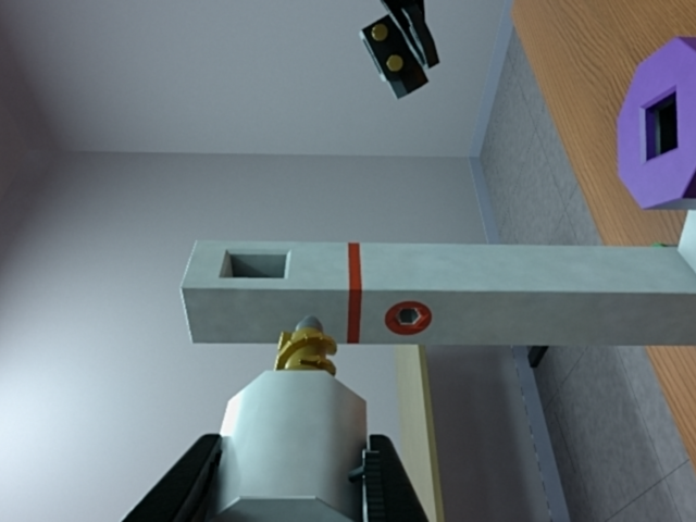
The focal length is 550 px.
> distance from camera to pixel <645, 114>?
(A) 6.9 centimeters
(B) 10.4 centimeters
(C) 4.6 centimeters
(D) 15.5 centimeters
D
> Tell me if the black bracket at <397, 52> is nearer to the camera than 80 centimeters.
(A) No
(B) Yes
B
> From the camera, how far is pixel <213, 449>?
(A) 8.3 centimeters
(B) 11.6 centimeters
A
> In this picture, how far from the camera is pixel <324, 443>?
(A) 8.0 centimeters
(B) 5.6 centimeters
A
> delta depth pixel <409, 262> vs pixel <230, 409>?
(A) 5.3 centimeters
(B) 8.3 centimeters
(C) 12.9 centimeters
B
